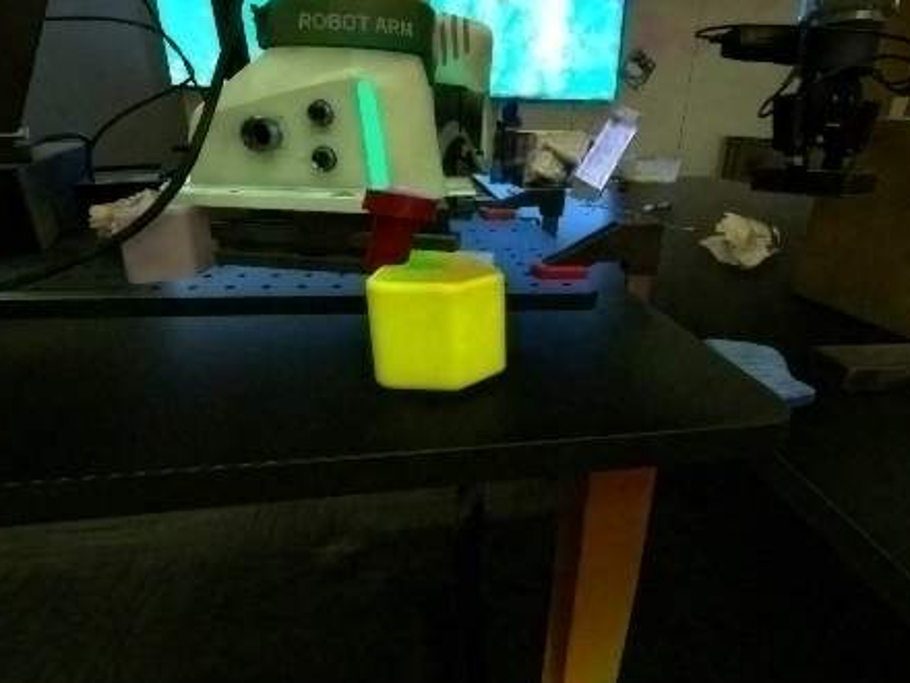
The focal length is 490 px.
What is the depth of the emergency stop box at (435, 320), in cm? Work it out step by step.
True size ≈ 9.1 cm
Edges: (431, 196), (438, 390)
Size in pixels = √((438 - 431)² + (390 - 196)²) = 194 px
Distance from the camera = focal length × true size / size in pixels = 490 × 9.1 / 194 = 23.0 cm
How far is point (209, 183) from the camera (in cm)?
35.9
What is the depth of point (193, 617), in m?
1.020
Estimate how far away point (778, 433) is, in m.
0.224
